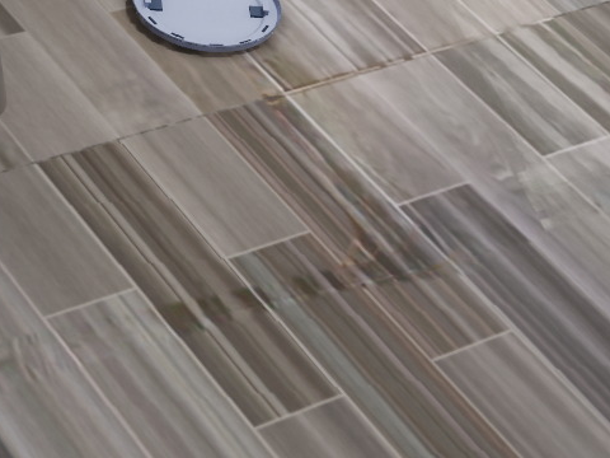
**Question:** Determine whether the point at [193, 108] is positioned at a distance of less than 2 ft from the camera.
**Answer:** no

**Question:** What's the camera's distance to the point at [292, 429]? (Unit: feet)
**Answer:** 3.8 ft

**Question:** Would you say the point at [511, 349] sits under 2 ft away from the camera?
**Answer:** no

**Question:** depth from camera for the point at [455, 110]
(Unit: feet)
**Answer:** 4.7 ft

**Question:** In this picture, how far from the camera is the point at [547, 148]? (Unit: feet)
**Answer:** 4.6 ft

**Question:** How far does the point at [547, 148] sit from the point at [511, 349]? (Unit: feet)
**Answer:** 0.7 ft

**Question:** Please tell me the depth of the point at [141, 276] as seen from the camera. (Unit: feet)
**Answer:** 4.0 ft

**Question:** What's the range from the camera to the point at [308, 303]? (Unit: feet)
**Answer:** 4.1 ft

